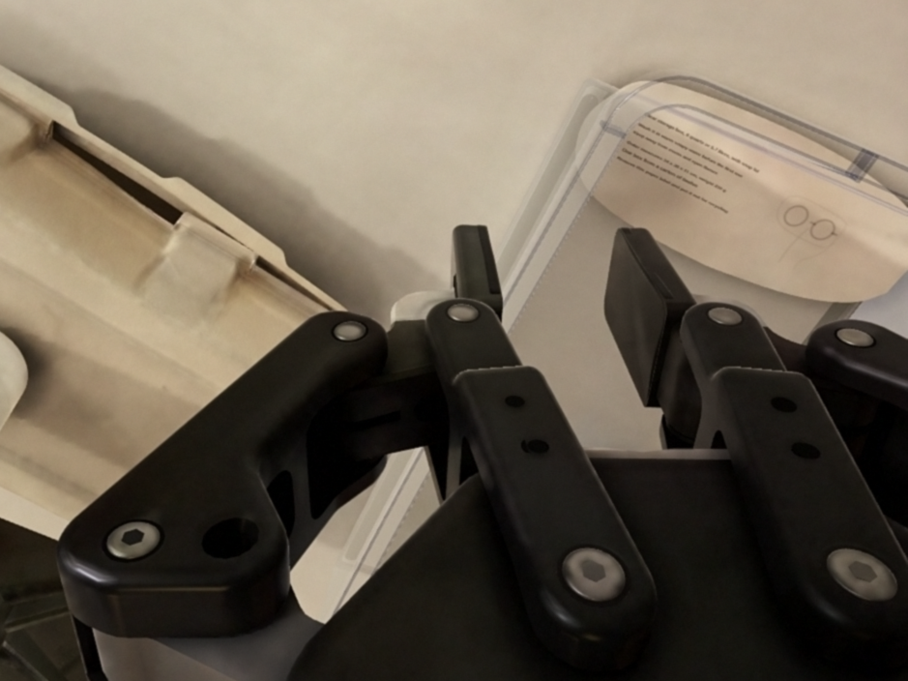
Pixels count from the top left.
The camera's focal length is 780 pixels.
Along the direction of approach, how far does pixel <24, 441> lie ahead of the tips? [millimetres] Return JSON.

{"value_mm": 79}

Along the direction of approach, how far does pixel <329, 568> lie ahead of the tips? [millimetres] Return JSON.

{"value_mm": 152}

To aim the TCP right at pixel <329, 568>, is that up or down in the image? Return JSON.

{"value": "down"}

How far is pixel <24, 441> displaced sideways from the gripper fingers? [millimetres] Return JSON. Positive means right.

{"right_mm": -174}

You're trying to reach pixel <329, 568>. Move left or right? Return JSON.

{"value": "left"}

